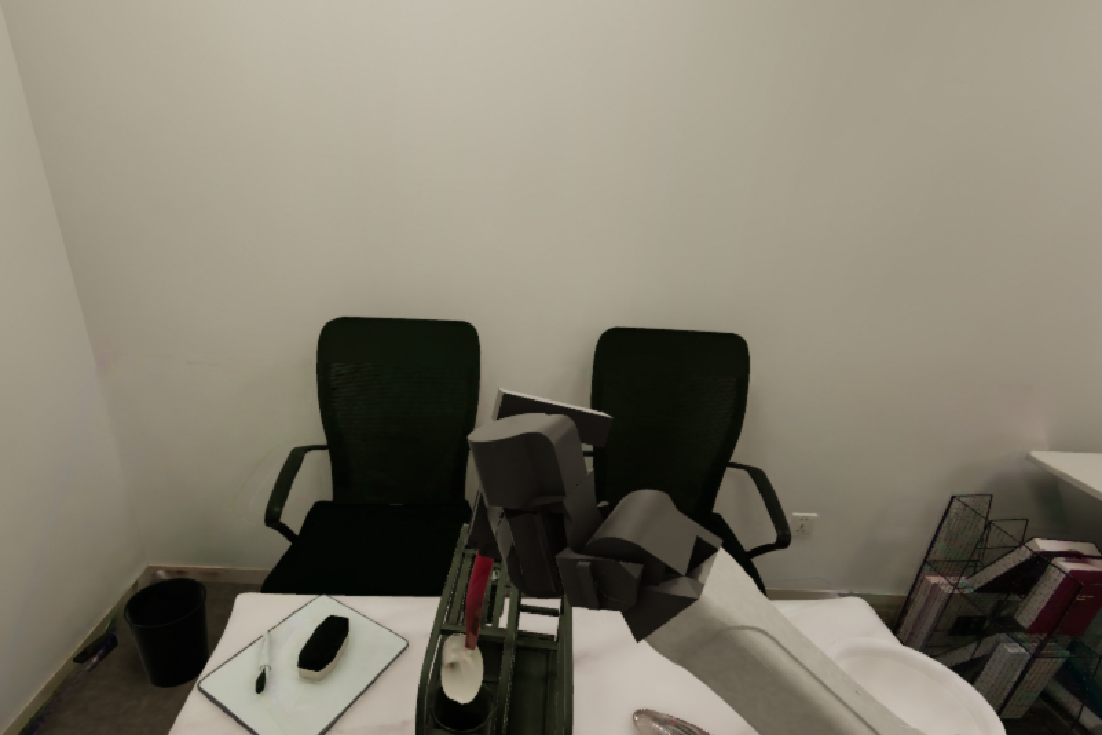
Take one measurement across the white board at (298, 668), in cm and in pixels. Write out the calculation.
Real size ≈ 25.7 cm
Endpoints: (243, 727), (354, 609)
Size in the image = sqrt((354 - 243)^2 + (727 - 609)^2) = 162 px
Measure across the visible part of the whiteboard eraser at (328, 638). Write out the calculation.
Real size ≈ 11.6 cm
Endpoints: (308, 679), (339, 616)
Size in the image = sqrt((339 - 308)^2 + (679 - 616)^2) = 70 px
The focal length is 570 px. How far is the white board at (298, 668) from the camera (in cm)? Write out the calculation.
Distance from the camera = focal length * real size / size in the image = 570 * 25.7 / 162 = 90.4 cm
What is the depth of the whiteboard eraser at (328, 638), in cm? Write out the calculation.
Distance from the camera = focal length * real size / size in the image = 570 * 11.6 / 70 = 94.5 cm
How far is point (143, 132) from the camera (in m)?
1.48
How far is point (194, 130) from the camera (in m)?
1.47
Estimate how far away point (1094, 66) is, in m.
1.42
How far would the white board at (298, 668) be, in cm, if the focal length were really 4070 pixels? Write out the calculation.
Distance from the camera = focal length * real size / size in the image = 4070 * 25.7 / 162 = 645.7 cm
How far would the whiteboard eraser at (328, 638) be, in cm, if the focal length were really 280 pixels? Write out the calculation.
Distance from the camera = focal length * real size / size in the image = 280 * 11.6 / 70 = 46.4 cm
